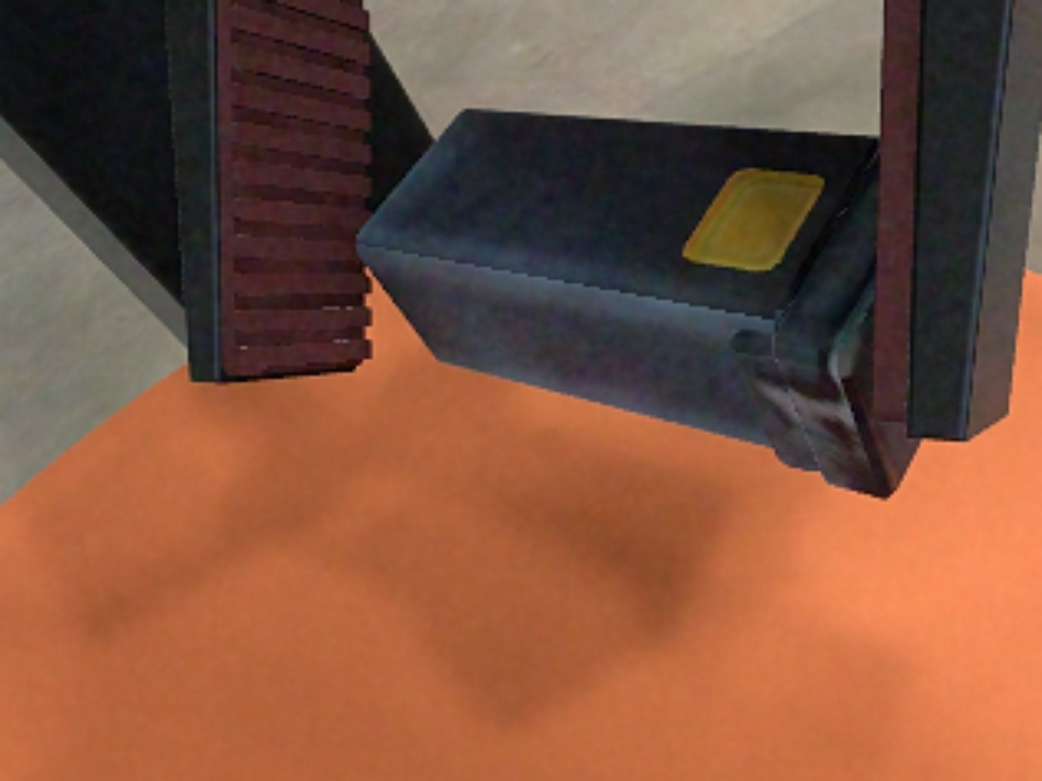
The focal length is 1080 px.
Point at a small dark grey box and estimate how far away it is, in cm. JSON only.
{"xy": [730, 327], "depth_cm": 10.4}
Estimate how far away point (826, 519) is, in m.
0.152
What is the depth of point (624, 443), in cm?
17.2
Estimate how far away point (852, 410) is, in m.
0.100
